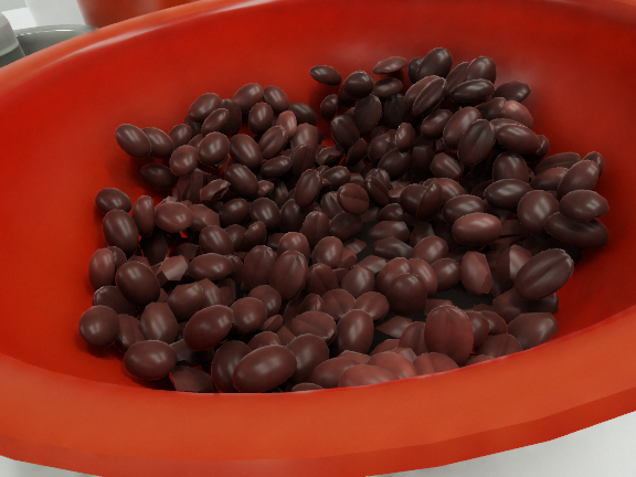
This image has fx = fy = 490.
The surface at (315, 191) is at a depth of 12.8 cm.
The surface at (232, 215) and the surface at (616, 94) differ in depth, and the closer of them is the surface at (616, 94).
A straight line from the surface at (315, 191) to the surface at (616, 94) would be 7.5 cm long.
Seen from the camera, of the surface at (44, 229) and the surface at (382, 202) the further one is the surface at (382, 202).
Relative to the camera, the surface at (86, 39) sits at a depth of 13.6 cm.
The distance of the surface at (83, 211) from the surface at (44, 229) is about 1.4 cm.
